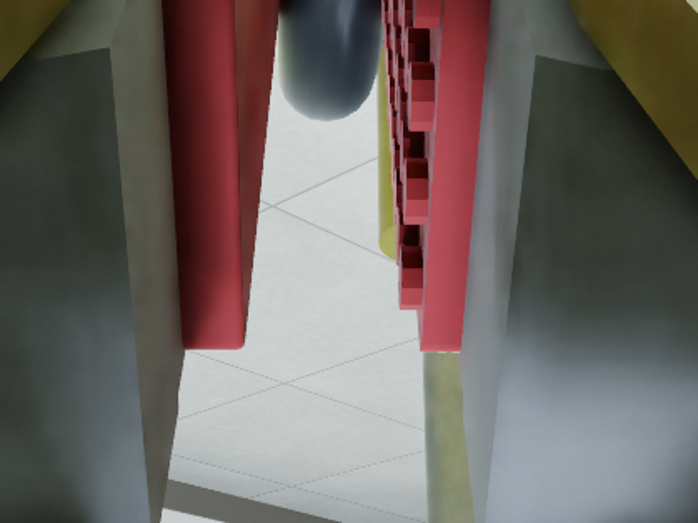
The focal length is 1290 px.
Estimate the camera's range to point (x=14, y=475). No need to be exact. 5 centimeters or so.
Estimate the camera's range to point (x=463, y=497). No need to be exact. 33 centimeters or so.
Estimate the camera's range to point (x=199, y=259). No need to be exact. 6 centimeters or so.
Estimate the camera's range to point (x=443, y=287). No need to be exact. 6 centimeters or so.
Estimate the camera's range to point (x=254, y=104). No need to be exact. 7 centimeters or so.
